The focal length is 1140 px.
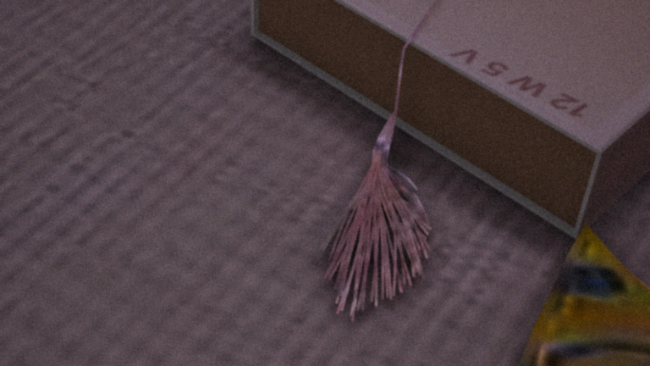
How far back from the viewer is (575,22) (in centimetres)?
39.7

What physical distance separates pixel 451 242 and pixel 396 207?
0.071ft

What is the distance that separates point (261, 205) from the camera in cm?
38.6

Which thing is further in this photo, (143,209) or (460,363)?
(143,209)

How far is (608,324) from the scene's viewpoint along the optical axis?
338 millimetres

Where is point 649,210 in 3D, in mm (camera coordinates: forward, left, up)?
(392, -112, -9)

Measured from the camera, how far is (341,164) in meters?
0.40

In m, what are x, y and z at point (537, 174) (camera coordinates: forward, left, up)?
(0.379, -0.070, 0.003)

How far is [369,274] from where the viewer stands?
36.6 centimetres

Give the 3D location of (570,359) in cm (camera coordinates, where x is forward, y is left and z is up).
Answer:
(32.9, -7.1, -5.1)

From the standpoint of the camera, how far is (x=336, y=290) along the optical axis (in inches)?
14.21

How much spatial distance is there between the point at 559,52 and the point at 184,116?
13.5 centimetres

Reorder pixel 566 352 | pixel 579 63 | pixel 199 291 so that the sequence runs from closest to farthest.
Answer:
1. pixel 566 352
2. pixel 199 291
3. pixel 579 63

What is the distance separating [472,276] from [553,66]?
0.07 m

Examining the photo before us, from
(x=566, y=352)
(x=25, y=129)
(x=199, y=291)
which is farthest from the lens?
(x=25, y=129)

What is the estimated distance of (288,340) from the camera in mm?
346

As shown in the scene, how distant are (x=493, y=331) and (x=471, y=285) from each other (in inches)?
0.75

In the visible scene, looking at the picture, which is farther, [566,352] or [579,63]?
[579,63]

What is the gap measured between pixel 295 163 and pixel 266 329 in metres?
0.07

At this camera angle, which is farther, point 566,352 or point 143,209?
point 143,209

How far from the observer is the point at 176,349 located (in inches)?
13.46

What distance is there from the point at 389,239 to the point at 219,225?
0.186ft

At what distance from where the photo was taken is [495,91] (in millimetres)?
370
